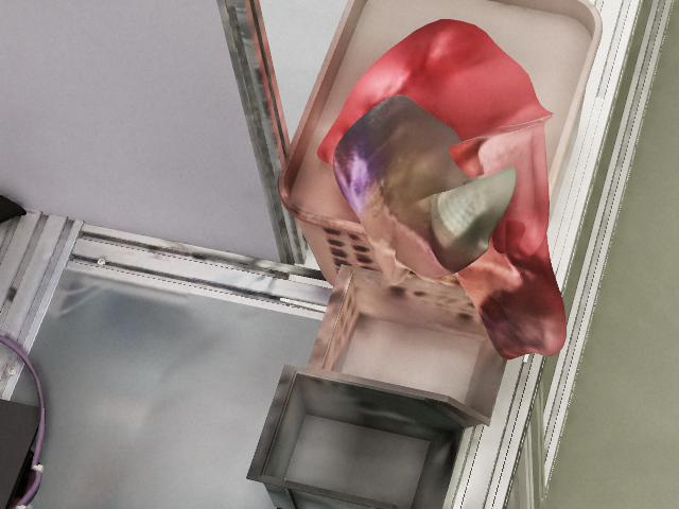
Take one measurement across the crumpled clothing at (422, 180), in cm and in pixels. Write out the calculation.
Real span ≈ 14.2 cm
Edges: (374, 254), (455, 131)
Span in pixels = sqrt((455 - 374)^2 + (254 - 131)^2) = 147 px
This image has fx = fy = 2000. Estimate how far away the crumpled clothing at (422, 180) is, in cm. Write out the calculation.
Depth = focal length * real span / span in pixels = 2000 * 14.2 / 147 = 193.2 cm
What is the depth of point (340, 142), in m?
1.967
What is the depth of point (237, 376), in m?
2.051
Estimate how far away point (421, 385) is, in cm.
202.8
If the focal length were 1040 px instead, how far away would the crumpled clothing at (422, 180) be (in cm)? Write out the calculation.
Depth = focal length * real span / span in pixels = 1040 * 14.2 / 147 = 100.5 cm
